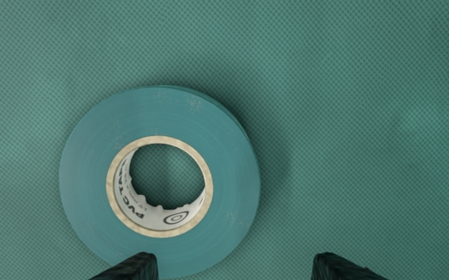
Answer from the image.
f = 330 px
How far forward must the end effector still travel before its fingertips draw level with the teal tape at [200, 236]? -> The teal tape: 30 mm.
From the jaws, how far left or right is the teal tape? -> Best guess: 11 mm to the left.
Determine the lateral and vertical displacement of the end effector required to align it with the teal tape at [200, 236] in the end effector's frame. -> The alignment correction needed for the teal tape at [200, 236] in the gripper frame is 11 mm to the left and 15 mm down.
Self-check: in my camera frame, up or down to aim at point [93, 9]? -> Move the hand up.
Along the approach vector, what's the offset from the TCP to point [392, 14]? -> 67 mm or so.
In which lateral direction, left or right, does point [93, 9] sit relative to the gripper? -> My answer: left.
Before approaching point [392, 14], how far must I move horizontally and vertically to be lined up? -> The offset is 61 mm to the right and 59 mm up.
